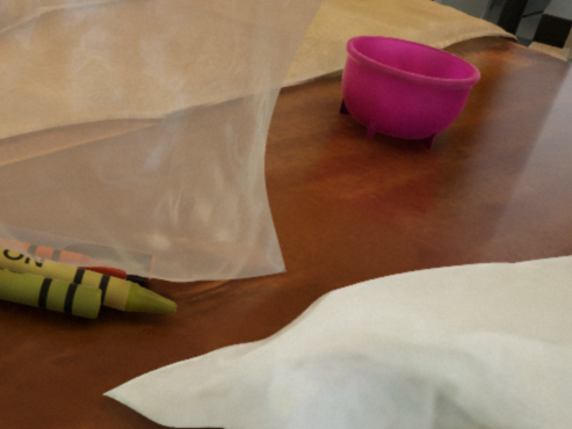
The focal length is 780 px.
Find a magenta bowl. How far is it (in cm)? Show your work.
Location: (403, 101)
Opposite edges: (342, 81), (465, 102)
Size in pixels = sqrt((465 - 342)**2 + (102 - 81)**2) = 125 px
Actual size ~ 5.3 cm
Depth = focal length * actual size / size in pixels = 780 * 5.3 / 125 = 33.1 cm
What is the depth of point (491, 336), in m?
0.159
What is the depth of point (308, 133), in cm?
33.6
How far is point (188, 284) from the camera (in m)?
0.218
